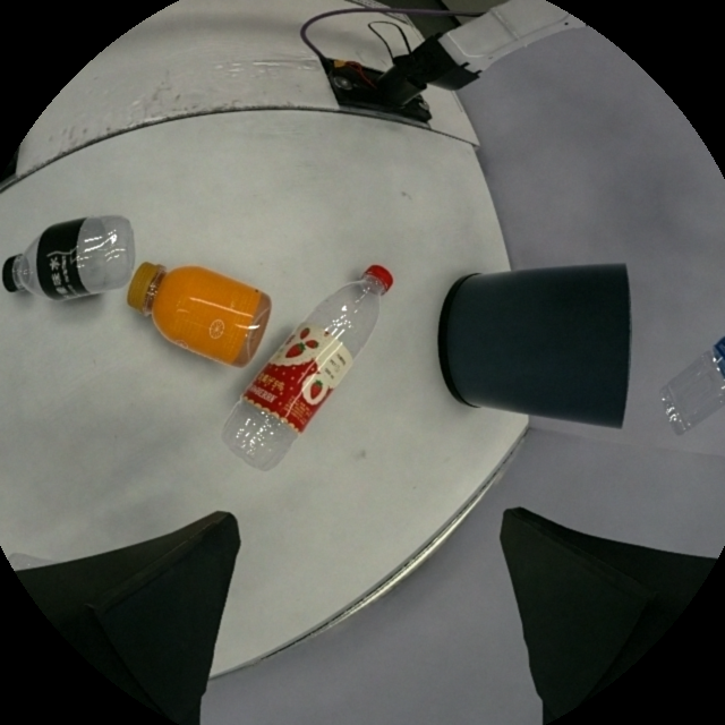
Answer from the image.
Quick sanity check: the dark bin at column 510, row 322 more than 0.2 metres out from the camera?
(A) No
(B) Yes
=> B
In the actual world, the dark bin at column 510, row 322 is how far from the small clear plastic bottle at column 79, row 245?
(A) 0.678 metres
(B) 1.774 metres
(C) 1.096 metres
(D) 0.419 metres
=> D
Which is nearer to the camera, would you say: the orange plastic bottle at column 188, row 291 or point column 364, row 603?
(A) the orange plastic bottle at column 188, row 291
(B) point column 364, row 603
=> A
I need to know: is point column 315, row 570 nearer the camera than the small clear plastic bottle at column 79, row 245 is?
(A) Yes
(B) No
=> B
